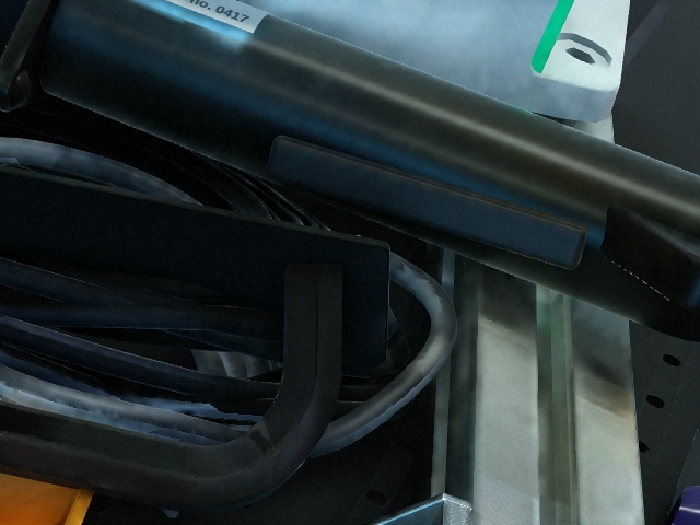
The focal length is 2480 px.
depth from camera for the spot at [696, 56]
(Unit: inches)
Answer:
34.1in
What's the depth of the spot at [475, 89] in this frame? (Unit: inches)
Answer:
24.6in
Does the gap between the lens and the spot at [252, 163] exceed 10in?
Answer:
yes
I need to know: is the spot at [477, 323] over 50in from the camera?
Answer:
no
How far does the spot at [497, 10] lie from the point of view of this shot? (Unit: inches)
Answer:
24.3in
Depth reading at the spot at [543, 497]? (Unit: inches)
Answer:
21.1in
